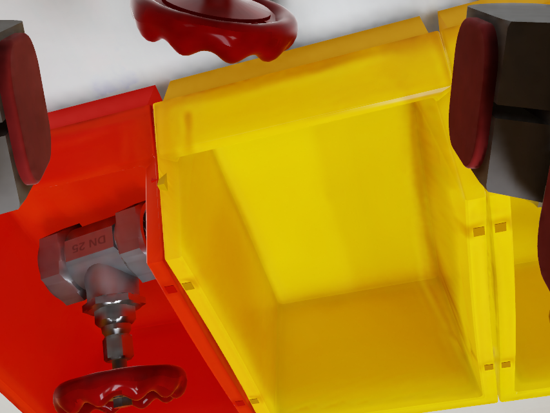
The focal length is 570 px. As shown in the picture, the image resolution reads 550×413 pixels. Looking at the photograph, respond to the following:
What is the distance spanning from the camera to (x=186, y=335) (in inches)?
14.14

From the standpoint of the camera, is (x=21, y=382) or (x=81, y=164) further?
(x=21, y=382)

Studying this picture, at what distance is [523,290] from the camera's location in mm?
318

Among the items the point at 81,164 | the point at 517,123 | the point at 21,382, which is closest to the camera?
the point at 517,123

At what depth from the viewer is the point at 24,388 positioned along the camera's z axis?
0.960 ft

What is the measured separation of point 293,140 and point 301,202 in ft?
0.131

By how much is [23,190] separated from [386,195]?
212mm

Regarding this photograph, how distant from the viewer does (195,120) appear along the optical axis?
0.238m

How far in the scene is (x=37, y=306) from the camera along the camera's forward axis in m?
0.317

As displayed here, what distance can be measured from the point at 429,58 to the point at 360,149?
69 millimetres

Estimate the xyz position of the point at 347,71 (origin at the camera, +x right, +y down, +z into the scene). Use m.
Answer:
(0.029, -0.054, 0.228)

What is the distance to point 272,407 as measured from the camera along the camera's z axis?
30.0 cm

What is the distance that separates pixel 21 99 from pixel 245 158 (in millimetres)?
173

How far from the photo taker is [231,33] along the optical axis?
0.616 ft

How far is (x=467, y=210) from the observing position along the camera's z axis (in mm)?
204

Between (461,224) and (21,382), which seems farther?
(21,382)

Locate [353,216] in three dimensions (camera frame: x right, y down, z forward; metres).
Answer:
(0.042, 0.005, 0.310)

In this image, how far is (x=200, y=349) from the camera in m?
0.258

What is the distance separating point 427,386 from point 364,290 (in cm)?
7.1

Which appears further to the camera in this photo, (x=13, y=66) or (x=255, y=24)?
(x=255, y=24)

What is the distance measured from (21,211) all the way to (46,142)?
19.2cm

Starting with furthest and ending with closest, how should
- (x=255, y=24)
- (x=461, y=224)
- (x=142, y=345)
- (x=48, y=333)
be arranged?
(x=142, y=345)
(x=48, y=333)
(x=461, y=224)
(x=255, y=24)

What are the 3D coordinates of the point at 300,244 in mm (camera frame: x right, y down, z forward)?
(14, 21, 323)
